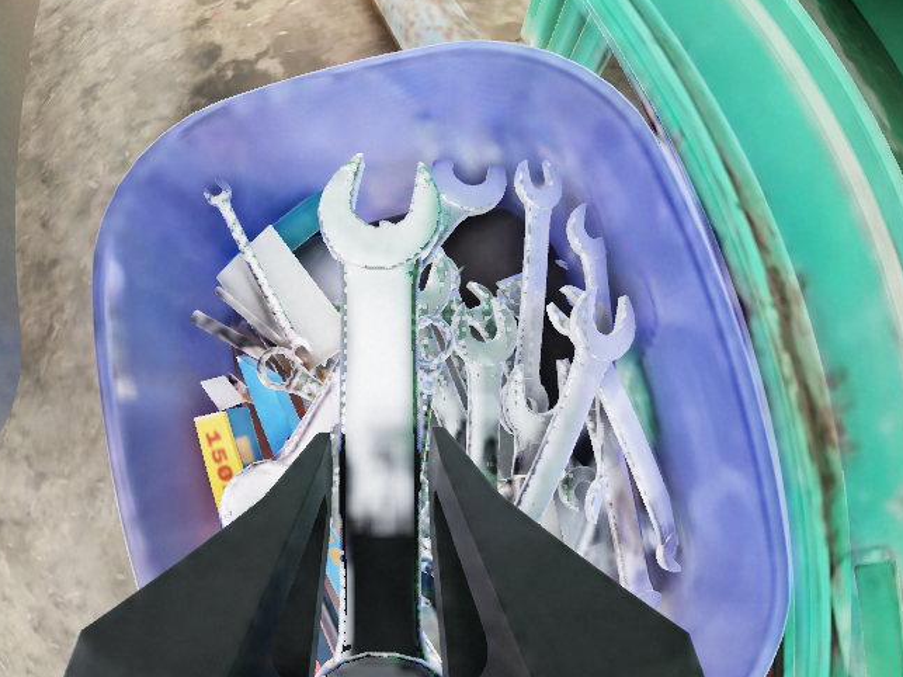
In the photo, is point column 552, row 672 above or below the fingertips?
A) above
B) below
B

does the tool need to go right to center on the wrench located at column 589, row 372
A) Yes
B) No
A

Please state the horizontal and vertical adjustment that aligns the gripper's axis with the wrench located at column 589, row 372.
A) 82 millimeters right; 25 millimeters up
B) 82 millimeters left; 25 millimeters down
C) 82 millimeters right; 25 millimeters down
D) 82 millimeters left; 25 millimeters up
C

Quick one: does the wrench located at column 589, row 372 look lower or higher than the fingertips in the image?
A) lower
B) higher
B

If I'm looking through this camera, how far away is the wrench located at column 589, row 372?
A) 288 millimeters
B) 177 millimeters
B

